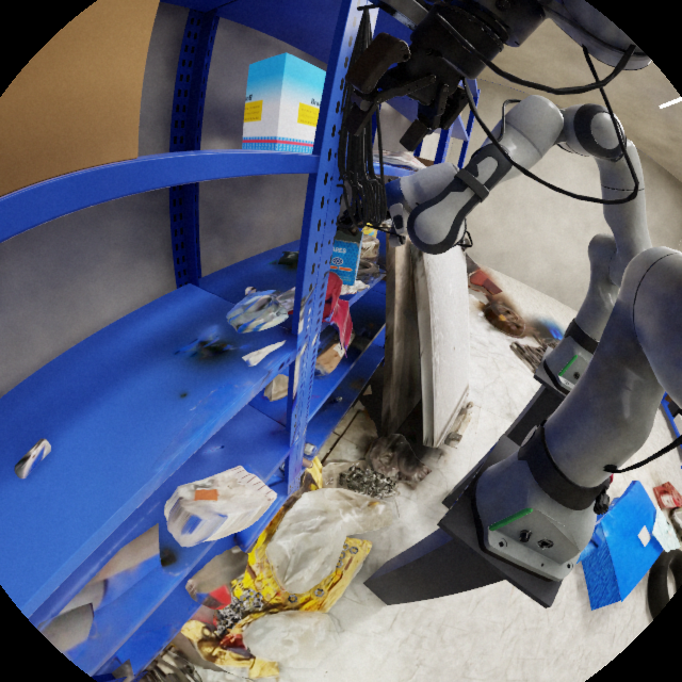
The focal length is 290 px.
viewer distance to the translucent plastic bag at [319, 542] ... 82.0 cm
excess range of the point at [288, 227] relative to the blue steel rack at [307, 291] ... 60.8 cm
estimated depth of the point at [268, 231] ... 99.7 cm
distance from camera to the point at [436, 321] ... 105.1 cm
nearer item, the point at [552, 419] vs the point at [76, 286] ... the point at [552, 419]
